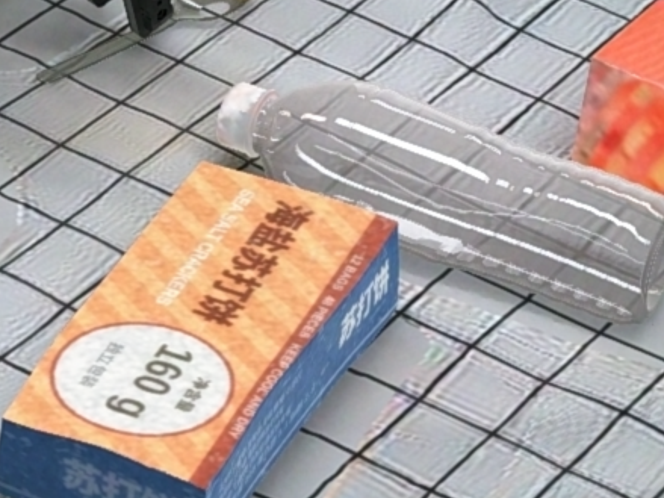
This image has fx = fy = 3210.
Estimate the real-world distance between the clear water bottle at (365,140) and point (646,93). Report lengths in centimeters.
14
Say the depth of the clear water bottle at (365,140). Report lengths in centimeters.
143
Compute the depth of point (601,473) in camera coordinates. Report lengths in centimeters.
134
